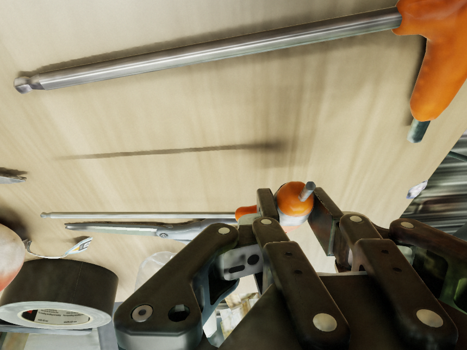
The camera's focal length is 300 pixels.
### Is the tape roll located at [77, 287] sitting left or right of the fingertips?
left

### How far does the TCP still need to travel forward to reach the level of the tape roll located at [77, 287] in centimeters? Leave out the unit.
12.0

